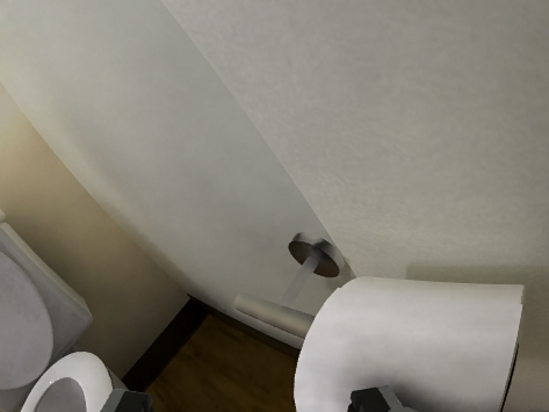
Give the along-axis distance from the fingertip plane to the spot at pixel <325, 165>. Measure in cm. 9 cm
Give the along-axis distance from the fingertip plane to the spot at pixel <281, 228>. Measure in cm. 17 cm
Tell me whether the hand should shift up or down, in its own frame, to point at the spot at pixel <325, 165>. up
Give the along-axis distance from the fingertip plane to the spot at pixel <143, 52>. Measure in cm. 12 cm
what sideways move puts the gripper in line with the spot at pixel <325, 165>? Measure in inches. right 2 in
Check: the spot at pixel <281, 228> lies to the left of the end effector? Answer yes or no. no
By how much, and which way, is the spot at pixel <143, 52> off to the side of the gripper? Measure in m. left 0.08 m
